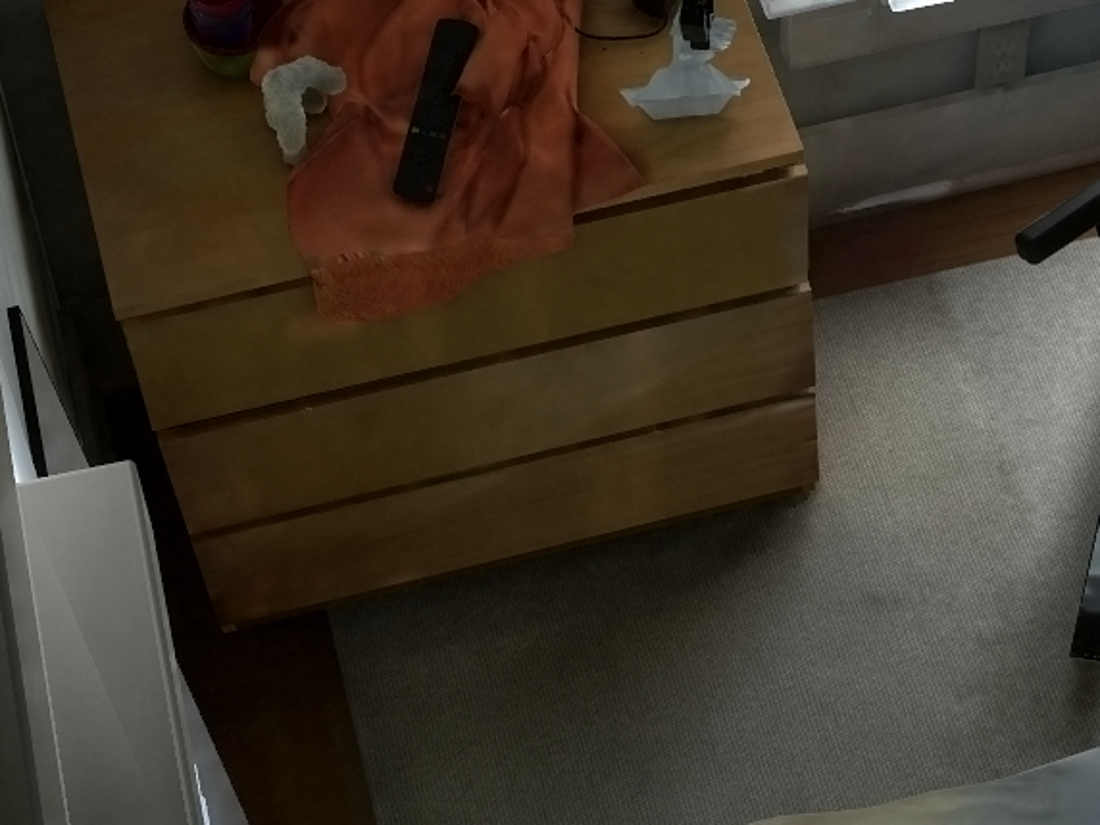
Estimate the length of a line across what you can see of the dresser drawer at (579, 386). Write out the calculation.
Actual size ≈ 80.4 cm
Edges: (171, 484), (813, 331)
Size in pixels = √((813 - 171)² + (484 - 331)²) = 660 px
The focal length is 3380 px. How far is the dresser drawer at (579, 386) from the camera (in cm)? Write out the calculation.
Distance from the camera = focal length × actual size / size in pixels = 3380 × 80.4 / 660 = 411.7 cm
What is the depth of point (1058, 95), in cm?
468.8
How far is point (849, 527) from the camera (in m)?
4.445
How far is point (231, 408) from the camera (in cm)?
399.6
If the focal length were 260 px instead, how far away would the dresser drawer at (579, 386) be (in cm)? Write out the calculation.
Distance from the camera = focal length × actual size / size in pixels = 260 × 80.4 / 660 = 31.7 cm
